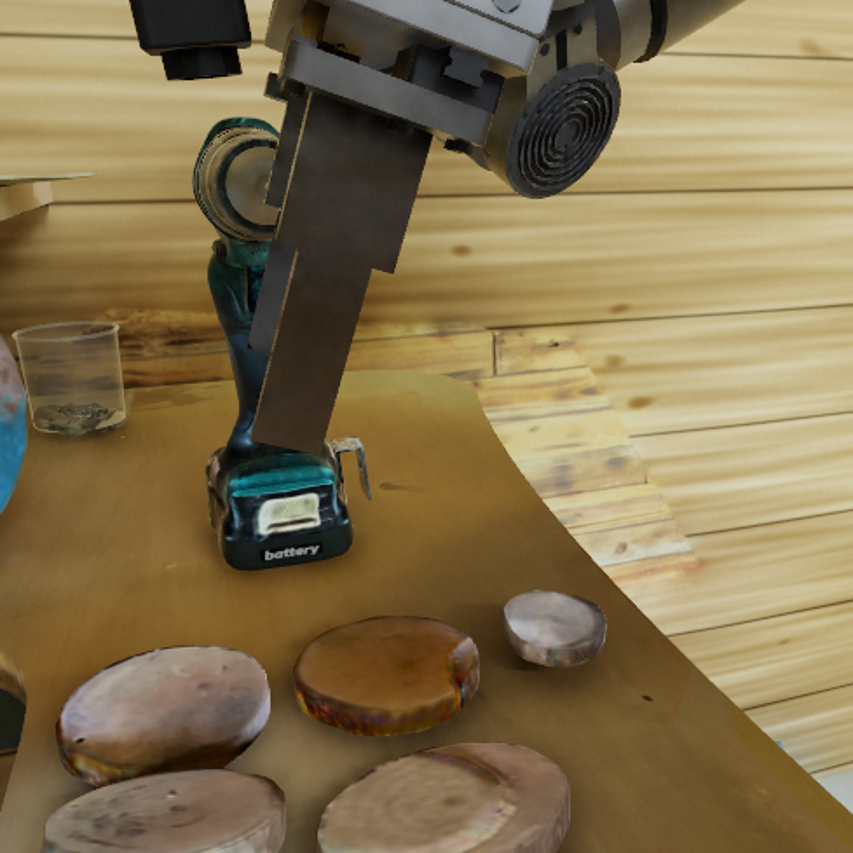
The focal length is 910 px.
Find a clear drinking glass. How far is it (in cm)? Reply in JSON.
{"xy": [56, 377], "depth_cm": 65.0}
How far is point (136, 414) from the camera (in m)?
0.717
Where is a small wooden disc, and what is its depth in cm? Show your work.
Location: (578, 637)
Opposite edges: (502, 622), (604, 636)
Apparent size = √((604 - 502)² + (636 - 622)²) = 103 px
Actual size ≈ 4.1 cm
Depth = focal length · actual size / apparent size = 910 · 4.1 / 103 = 36.2 cm
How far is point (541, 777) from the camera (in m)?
0.283
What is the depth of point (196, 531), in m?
0.493
